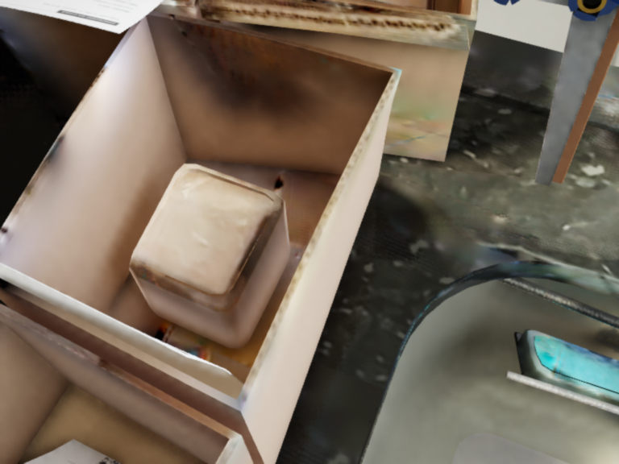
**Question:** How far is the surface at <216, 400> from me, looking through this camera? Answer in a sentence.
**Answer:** It's 241 mm away.

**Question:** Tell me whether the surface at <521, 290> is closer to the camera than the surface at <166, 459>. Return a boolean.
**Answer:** False

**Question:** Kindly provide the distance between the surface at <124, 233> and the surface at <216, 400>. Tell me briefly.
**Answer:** Approximately 160 mm.

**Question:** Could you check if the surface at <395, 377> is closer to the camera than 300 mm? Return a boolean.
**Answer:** False

